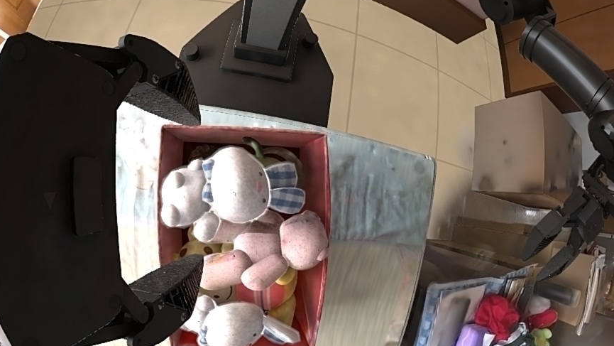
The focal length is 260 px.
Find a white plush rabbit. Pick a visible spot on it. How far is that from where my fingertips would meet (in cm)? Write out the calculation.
Where the fingertips would meet: at (205, 189), depth: about 19.8 cm
White plush rabbit: at (235, 177), depth: about 21.6 cm
Forward = object depth - fingertip depth = 21.6 - 19.8 = 1.8 cm
Right of the fingertips: about 2.0 cm
Down from the fingertips: about -1.1 cm
Total distance = sqrt(forward^2 + right^2 + down^2) = sqrt(1.8^2 + 2.0^2 + (-1.1)^2) = 2.9 cm
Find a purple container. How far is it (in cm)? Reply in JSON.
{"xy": [472, 344], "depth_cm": 50.5}
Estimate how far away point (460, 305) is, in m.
0.548
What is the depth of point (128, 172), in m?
0.358
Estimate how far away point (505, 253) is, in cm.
103.0
